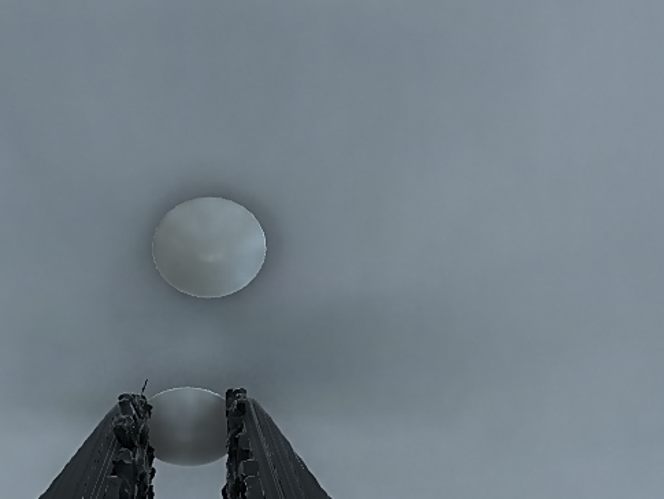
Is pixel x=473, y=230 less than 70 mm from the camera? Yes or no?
No.
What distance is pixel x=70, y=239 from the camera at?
Approximately 91 mm.
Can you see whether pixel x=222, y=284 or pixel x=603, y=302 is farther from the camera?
Pixel x=603, y=302.
